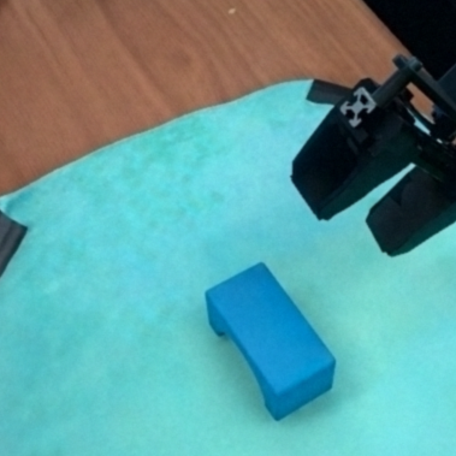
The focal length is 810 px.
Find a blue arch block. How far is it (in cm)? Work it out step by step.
Pixel: (255, 331)
Opposite edges: (229, 277), (312, 400)
Apparent size = √((312 − 229)² + (400 − 277)²) = 148 px
Real size ≈ 6.4 cm
Distance from the camera = focal length × real size ÷ apparent size = 810 × 6.4 ÷ 148 = 35.0 cm
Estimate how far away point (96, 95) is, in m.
0.451
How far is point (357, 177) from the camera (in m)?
0.283
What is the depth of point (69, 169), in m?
0.417
